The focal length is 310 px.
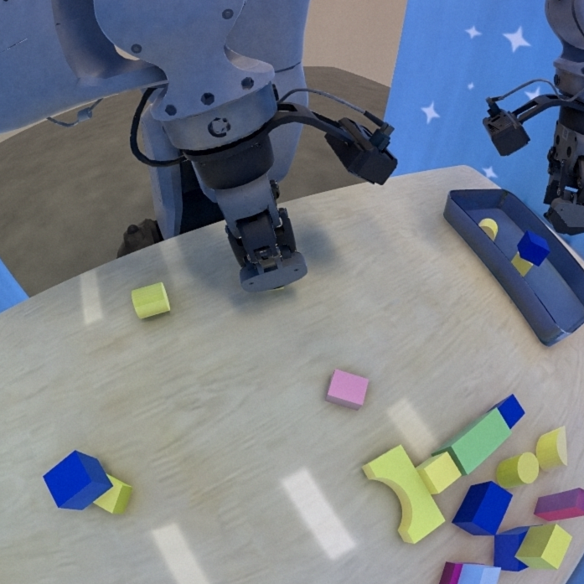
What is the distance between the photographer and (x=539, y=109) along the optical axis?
0.191 meters

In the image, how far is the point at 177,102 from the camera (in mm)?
132

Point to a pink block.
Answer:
(343, 391)

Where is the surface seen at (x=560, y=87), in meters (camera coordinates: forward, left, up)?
(0.174, -0.271, 0.208)

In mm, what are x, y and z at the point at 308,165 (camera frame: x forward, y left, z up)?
(1967, -116, 862)

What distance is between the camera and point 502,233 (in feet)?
1.373

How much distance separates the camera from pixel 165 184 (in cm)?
41.4

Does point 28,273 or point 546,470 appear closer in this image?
point 546,470

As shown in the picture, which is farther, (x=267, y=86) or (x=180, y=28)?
(x=267, y=86)

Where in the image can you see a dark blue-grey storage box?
(557, 290)

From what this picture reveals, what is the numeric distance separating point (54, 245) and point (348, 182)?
183.7 cm

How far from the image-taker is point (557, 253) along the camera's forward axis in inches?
14.72

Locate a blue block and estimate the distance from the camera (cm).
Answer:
[69,489], 13.1 cm

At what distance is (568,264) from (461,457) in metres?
0.407

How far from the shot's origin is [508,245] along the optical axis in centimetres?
40.0

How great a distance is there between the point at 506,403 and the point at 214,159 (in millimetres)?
300

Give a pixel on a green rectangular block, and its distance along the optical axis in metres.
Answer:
[491,429], 0.194 metres

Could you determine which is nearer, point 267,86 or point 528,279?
point 267,86

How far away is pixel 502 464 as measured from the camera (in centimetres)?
19.8

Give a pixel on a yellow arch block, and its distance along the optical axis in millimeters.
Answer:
(411, 496), 176 millimeters

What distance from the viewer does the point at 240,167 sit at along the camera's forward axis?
0.606 feet

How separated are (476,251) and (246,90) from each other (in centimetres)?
37.1
